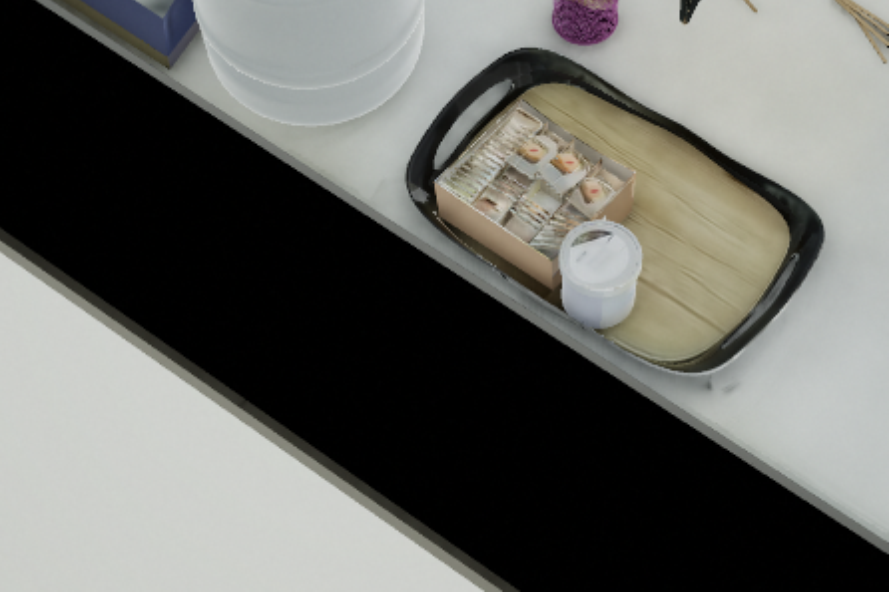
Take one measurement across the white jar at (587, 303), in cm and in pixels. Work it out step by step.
Physical size: about 7.7 cm
Edges: (562, 301), (631, 307)
Size in the image = sqrt((631 - 562)^2 + (307 - 301)^2) = 69 px
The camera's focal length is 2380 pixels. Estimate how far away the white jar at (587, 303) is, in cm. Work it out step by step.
Distance = focal length * physical size / size in the image = 2380 * 7.7 / 69 = 265.6 cm
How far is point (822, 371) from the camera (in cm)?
261.7
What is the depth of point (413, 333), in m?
2.977
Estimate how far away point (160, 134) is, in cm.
304.1
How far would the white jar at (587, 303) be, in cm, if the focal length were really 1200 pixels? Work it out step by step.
Distance = focal length * physical size / size in the image = 1200 * 7.7 / 69 = 133.9 cm
